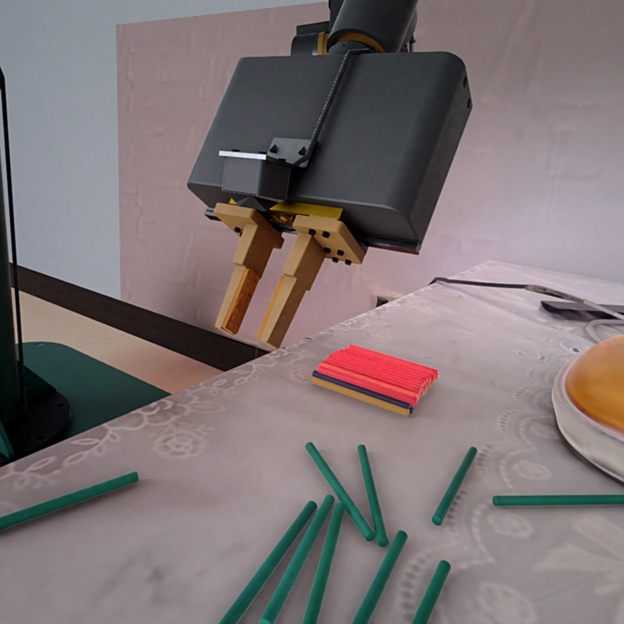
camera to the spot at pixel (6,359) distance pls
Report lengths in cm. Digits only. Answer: 62.7
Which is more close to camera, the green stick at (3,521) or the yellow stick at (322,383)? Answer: green stick
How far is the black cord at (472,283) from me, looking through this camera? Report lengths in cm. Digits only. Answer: 69.6
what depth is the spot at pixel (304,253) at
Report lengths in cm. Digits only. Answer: 25.9
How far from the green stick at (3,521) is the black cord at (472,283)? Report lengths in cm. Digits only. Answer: 61.1
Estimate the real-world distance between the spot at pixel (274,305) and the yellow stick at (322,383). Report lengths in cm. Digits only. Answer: 12.2
